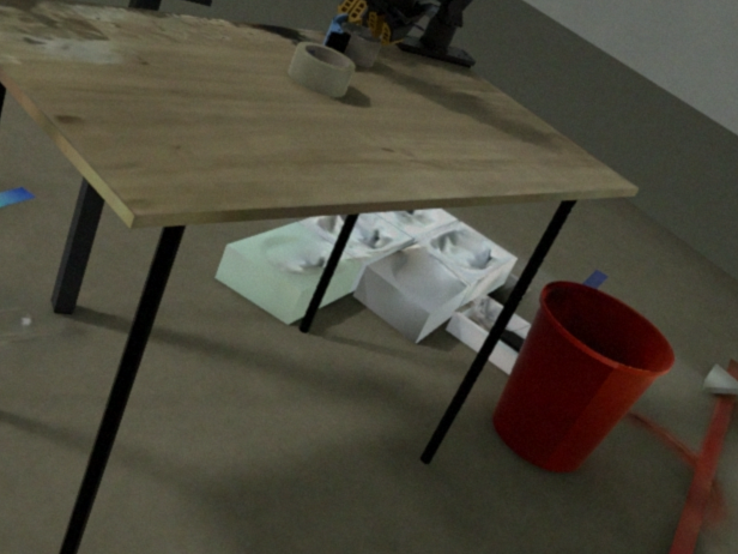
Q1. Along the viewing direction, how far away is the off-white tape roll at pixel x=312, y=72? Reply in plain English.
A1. That's 1.54 m.

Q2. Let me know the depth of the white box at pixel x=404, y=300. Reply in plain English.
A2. The depth is 2.48 m.

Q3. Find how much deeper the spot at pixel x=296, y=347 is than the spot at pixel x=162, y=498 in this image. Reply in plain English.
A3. By about 0.56 m.

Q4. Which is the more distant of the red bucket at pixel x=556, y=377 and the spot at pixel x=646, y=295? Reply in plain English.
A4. The spot at pixel x=646, y=295, by depth.

